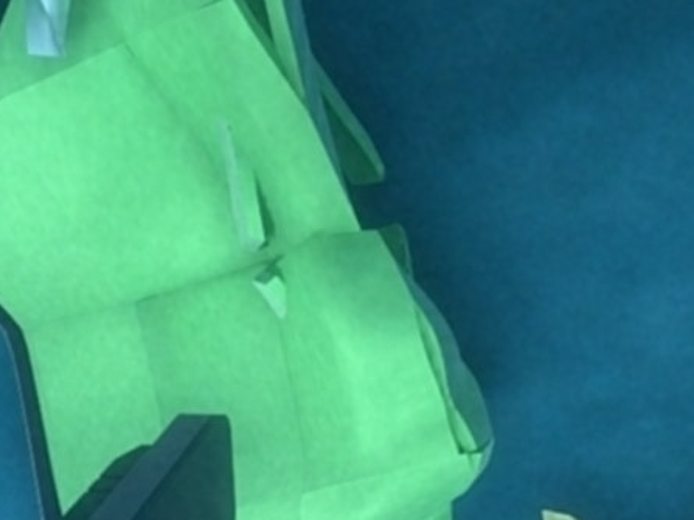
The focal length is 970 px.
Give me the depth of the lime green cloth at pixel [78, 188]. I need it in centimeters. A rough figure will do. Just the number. 23
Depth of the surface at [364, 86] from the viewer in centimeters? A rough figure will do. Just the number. 24
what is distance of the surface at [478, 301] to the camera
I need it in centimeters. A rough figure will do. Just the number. 24
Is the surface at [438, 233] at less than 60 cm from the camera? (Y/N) Y.
